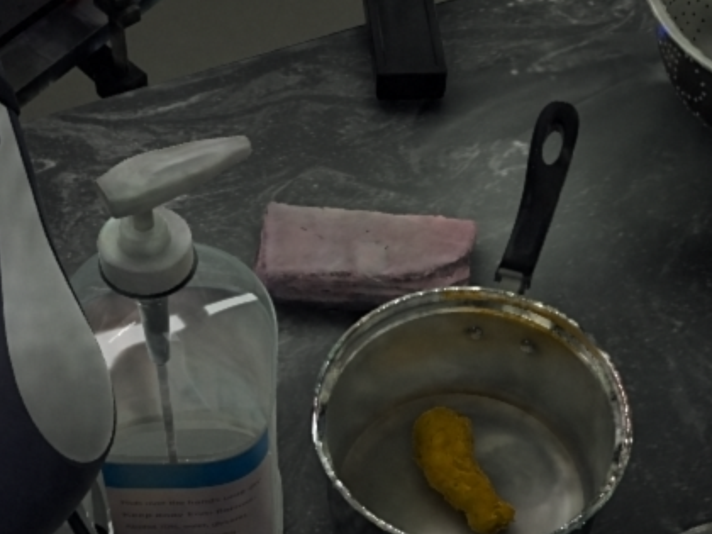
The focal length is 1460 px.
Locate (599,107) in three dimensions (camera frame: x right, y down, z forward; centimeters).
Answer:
(18.6, -12.3, 110.8)

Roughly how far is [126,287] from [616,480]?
28.6 cm

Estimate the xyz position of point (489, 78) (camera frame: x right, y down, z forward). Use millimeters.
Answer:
(103, -145, 1124)

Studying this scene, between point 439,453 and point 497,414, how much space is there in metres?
0.070

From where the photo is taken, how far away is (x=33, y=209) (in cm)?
55.7

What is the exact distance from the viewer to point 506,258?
0.867 meters

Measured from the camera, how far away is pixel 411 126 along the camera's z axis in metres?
1.087

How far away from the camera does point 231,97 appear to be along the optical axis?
1.101 meters

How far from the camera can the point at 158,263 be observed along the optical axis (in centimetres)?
64.7

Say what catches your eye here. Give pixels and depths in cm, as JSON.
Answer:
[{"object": "steel pot", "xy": [538, 382], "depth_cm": 88.9}, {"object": "black rectangular block", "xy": [404, 65], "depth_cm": 109.1}]

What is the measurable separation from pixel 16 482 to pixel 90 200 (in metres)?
0.542

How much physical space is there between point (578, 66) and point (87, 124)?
37.3 cm

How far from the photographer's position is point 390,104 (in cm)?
110.2

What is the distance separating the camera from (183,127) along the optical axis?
3.538ft

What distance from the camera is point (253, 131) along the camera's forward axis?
1078 mm
